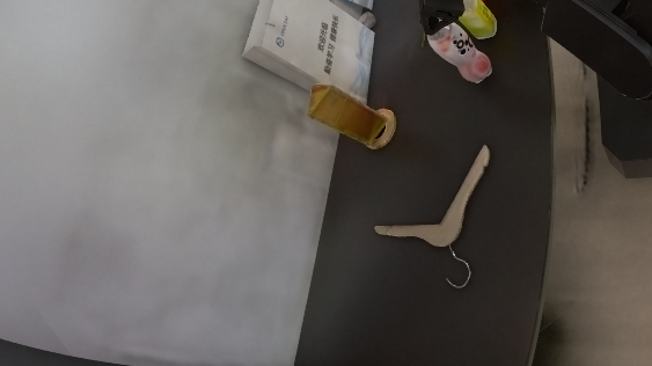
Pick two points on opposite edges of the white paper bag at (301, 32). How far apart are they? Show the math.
Real size ≈ 35.6 cm
Endpoints: (257, 10), (370, 68)
Apparent size = √((370 - 257)² + (68 - 10)²) = 127 px
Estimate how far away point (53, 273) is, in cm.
54.4
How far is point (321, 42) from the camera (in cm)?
93.1
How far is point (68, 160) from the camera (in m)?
0.597
